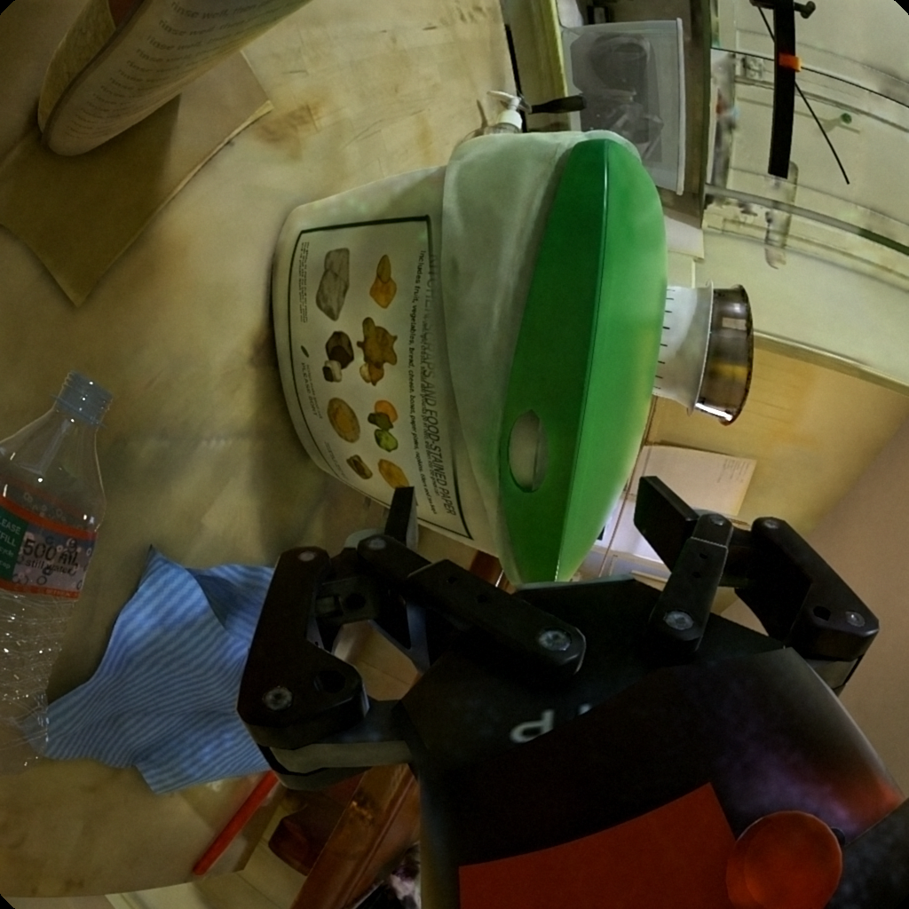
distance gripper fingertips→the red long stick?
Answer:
44.0 cm
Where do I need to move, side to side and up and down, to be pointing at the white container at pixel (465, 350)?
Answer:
left by 2.3 cm, then up by 5.2 cm
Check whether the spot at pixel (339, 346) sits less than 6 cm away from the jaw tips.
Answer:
no
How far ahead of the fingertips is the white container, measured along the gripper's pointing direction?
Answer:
3.3 cm
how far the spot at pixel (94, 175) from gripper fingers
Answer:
25.3 cm
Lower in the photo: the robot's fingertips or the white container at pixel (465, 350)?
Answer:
the robot's fingertips
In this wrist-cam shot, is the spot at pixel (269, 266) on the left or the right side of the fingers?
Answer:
left
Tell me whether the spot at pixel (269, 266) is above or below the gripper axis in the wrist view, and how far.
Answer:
up by 10.3 cm
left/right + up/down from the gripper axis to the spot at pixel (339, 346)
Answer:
left by 9.2 cm, then up by 4.9 cm
